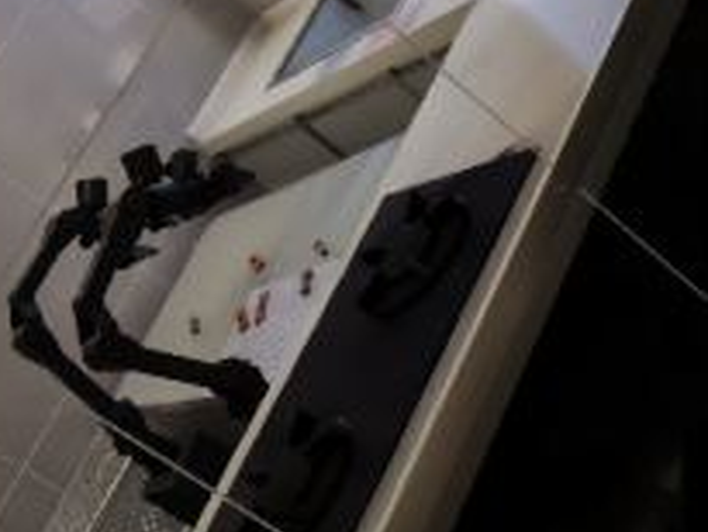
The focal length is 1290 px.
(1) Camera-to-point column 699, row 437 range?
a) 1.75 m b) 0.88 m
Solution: a
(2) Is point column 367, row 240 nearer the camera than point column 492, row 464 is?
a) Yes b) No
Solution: b
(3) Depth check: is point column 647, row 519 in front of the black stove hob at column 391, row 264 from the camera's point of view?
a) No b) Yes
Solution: a
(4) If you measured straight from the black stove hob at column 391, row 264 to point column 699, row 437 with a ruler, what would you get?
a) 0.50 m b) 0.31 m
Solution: a
